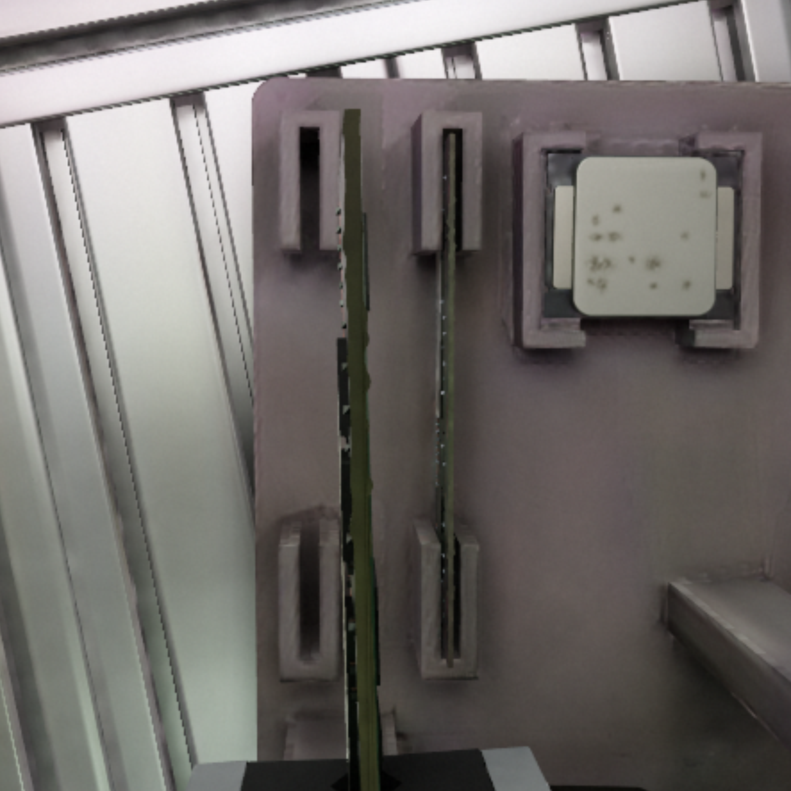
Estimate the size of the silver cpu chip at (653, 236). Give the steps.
True size: about 5.3 cm
Opposite edges: (545, 236), (737, 236)
Size in the image = 737 - 545 = 192 px
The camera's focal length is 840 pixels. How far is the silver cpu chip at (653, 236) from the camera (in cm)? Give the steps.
Depth = focal length * true size / size in the image = 840 * 5.3 / 192 = 23.2 cm
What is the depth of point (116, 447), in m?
0.255
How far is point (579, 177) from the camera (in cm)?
22.5
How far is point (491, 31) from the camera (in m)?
0.245
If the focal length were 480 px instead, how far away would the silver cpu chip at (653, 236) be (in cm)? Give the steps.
Depth = focal length * true size / size in the image = 480 * 5.3 / 192 = 13.2 cm
